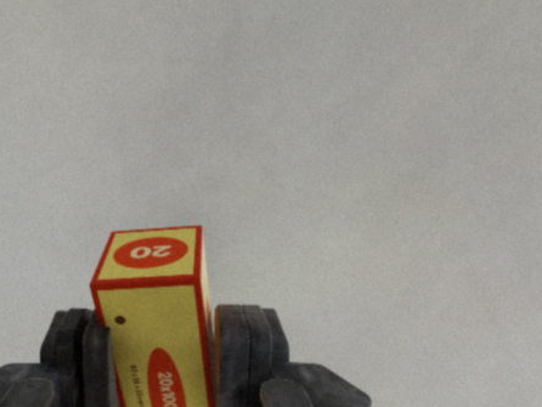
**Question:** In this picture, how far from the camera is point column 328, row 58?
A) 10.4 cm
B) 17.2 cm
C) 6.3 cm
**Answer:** B)

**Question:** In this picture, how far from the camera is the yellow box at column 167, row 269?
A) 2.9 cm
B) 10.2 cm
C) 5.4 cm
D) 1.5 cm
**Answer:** B)

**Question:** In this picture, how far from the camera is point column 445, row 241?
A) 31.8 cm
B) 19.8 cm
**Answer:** B)

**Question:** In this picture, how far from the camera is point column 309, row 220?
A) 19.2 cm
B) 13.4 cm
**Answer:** A)

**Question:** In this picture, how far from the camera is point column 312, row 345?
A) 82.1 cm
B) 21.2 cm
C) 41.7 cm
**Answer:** B)

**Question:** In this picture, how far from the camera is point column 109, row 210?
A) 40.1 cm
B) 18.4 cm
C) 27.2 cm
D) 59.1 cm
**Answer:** B)

